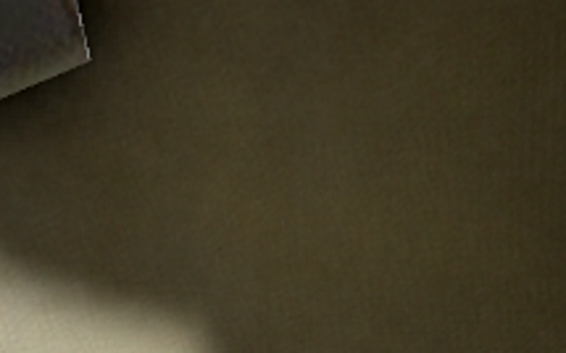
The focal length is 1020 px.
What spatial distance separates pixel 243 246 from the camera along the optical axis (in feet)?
0.449

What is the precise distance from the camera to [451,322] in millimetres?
144

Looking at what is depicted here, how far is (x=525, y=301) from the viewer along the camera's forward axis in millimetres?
145

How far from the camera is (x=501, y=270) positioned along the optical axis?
0.468 ft

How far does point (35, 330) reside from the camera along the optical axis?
0.138m

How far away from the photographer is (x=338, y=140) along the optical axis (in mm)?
134

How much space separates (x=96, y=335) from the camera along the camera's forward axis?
0.456ft

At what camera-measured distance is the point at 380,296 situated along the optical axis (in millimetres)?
142

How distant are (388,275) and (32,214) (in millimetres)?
49

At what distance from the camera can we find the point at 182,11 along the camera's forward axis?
0.126m

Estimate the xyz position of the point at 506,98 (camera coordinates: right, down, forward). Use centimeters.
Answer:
(2.9, -1.0, 13.5)

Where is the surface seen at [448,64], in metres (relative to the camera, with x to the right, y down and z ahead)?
(0.021, -0.014, 0.132)

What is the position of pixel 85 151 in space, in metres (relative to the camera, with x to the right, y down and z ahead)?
(-0.025, -0.003, 0.130)

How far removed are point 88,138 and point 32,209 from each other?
0.48 inches
